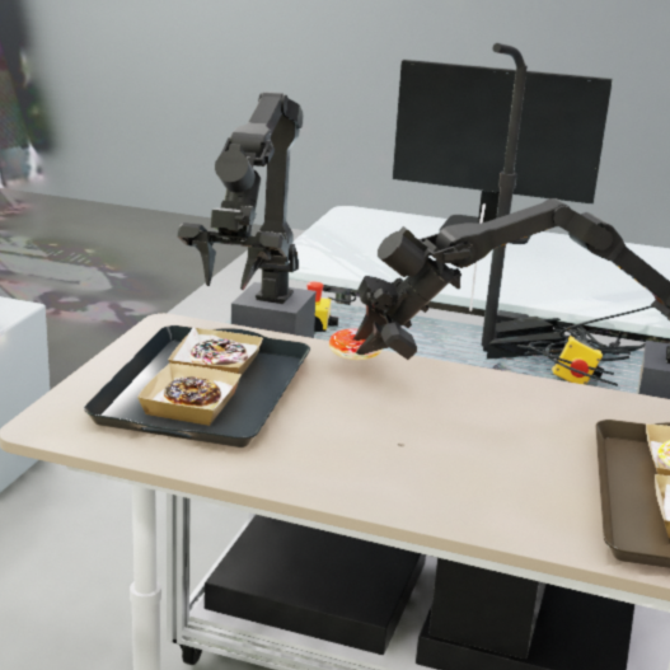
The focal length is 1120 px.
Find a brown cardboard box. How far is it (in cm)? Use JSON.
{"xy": [200, 416], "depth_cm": 178.2}
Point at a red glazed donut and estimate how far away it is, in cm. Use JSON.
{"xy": [342, 341], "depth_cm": 197.5}
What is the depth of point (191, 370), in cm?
191.7
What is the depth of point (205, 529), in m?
3.170
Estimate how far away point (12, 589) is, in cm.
288.0
